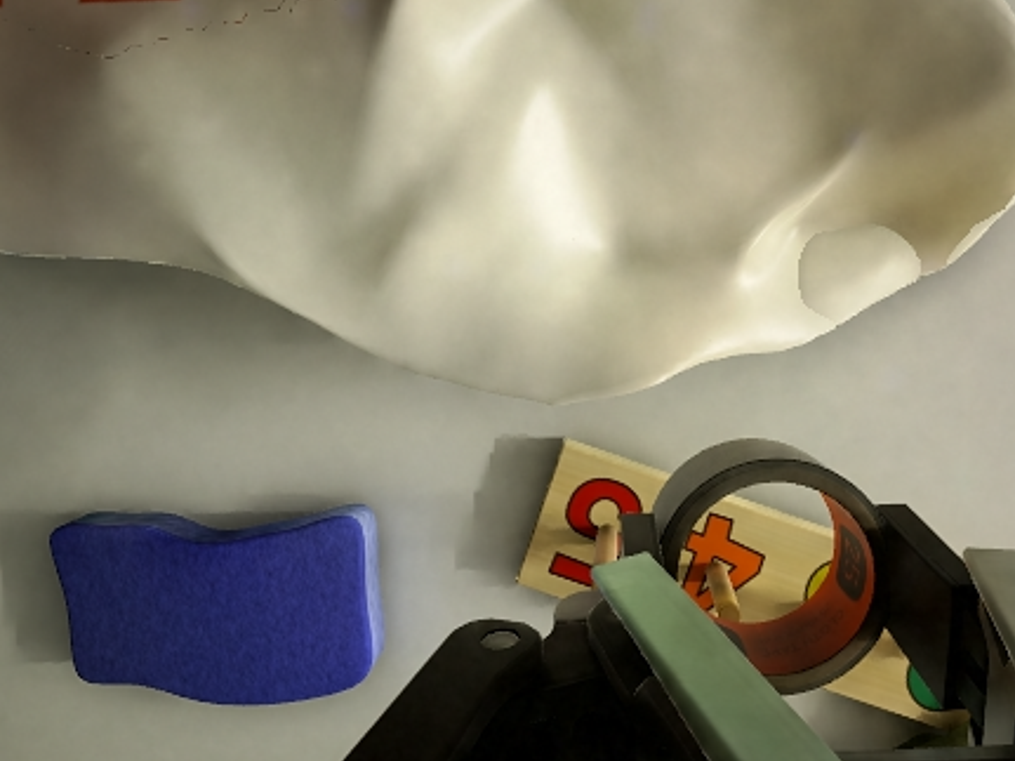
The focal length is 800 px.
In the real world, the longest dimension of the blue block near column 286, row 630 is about 4.5 in.
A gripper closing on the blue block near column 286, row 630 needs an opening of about 2.5 in.
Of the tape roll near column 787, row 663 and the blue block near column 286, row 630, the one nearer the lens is the tape roll.
